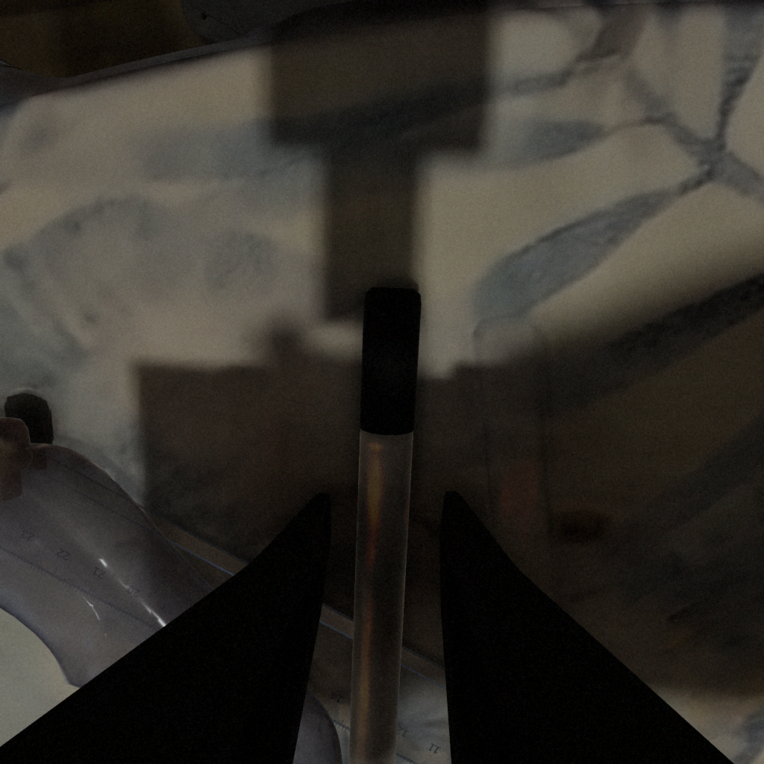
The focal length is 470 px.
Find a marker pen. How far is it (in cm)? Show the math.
Location: (379, 667)
Edges: (356, 525), (408, 526)
Size in the image = √((408 − 356)² + (526 − 525)²) = 52 px
Actual size ≈ 1.2 cm
Distance from the camera = focal length × actual size ÷ size in the image = 470 × 1.2 ÷ 52 = 10.8 cm
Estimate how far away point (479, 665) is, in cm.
8.7
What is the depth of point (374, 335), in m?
0.097
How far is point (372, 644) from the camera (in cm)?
10.8
